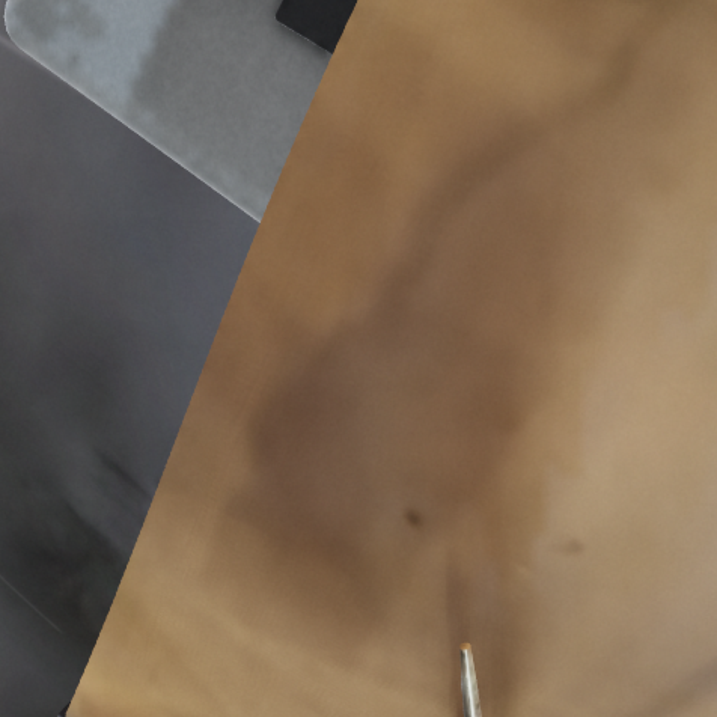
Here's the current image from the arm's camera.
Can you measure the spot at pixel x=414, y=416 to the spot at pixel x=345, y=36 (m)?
Roughly 0.052 m.
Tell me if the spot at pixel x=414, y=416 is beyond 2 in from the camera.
yes
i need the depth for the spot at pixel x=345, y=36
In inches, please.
About 3.6 in.
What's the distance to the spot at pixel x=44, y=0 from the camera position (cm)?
I'd estimate 52.8 cm.
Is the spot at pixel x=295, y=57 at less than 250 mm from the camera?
no
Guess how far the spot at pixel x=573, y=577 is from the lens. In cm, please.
Estimated at 10.2 cm.
